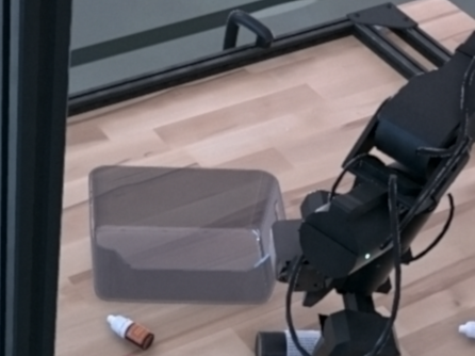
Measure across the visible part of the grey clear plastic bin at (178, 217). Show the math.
Physical span ≈ 14.5 cm
Opposite edges: (185, 303), (188, 167)
Apparent span = √((188 − 185)² + (303 − 167)²) = 136 px
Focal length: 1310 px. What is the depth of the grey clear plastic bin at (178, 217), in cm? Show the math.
Depth = focal length × physical span / apparent span = 1310 × 14.5 / 136 = 139.7 cm
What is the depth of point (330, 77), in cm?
163.7
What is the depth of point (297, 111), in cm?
157.6
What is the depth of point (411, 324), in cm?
131.2
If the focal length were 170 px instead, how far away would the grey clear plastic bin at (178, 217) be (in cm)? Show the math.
Depth = focal length × physical span / apparent span = 170 × 14.5 / 136 = 18.1 cm
